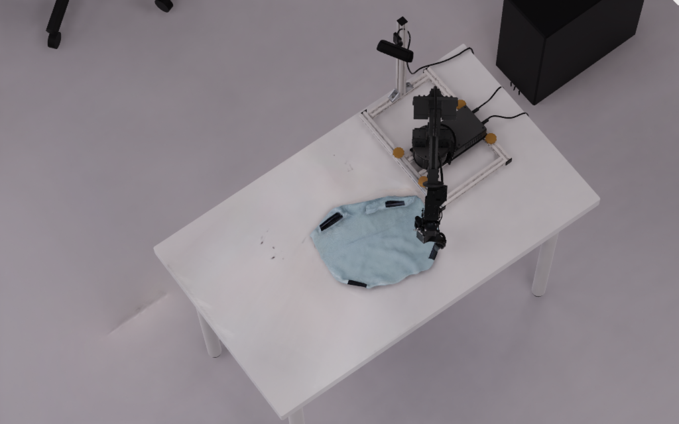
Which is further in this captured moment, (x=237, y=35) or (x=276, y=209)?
(x=237, y=35)

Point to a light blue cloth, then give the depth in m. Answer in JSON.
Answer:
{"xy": [385, 248], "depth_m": 4.370}

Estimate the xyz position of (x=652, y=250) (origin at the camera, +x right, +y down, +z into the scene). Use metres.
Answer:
(0.933, 0.113, 5.145)

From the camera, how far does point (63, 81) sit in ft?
17.800

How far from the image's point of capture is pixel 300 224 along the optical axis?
440.6 centimetres

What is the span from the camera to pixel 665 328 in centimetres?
504.2

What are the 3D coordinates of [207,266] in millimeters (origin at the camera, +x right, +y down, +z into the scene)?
(-332, 138, 4364)

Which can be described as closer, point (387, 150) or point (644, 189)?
point (387, 150)

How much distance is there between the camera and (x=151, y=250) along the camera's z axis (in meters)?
5.181

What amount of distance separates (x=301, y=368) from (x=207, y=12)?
1662mm

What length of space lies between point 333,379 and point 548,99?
1514mm

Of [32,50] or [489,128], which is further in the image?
[32,50]

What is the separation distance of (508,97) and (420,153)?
0.329 metres

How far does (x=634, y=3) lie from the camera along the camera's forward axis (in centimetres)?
522.2

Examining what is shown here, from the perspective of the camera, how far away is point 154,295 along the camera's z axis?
512.0cm

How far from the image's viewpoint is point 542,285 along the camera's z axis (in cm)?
499.9

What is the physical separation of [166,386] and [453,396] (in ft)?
2.717

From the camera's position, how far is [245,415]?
4961mm
